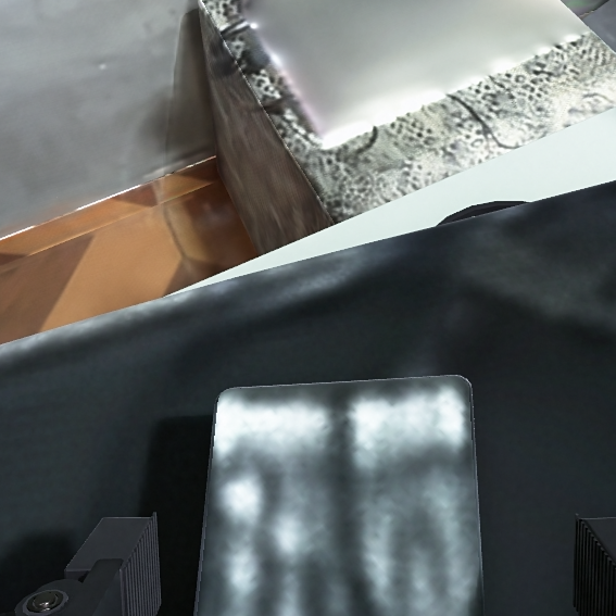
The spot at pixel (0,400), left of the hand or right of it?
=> Hmm, left.
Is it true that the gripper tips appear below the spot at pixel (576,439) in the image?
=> Yes.
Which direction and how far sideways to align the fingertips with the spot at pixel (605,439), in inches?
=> 2.4 inches to the right or so.
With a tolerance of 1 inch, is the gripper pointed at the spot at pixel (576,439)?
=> No.
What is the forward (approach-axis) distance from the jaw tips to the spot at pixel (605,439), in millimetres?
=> Approx. 49 millimetres.
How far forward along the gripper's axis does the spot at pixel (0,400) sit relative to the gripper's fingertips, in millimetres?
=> The spot at pixel (0,400) is 58 millimetres ahead.
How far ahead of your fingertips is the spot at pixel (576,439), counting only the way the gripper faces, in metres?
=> 0.049 metres.
